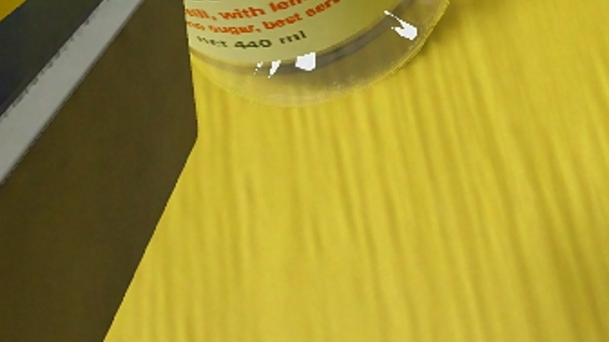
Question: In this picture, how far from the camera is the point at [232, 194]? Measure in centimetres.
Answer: ~20.4 cm

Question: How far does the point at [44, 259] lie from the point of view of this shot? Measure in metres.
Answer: ~0.058 m

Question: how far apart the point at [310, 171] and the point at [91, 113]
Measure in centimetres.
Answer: ~13.6 cm

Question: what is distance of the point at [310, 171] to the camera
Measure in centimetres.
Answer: ~20.0 cm

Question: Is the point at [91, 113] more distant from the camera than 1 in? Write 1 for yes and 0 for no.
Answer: 1

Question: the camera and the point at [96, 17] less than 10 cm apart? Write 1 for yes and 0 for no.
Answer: 1

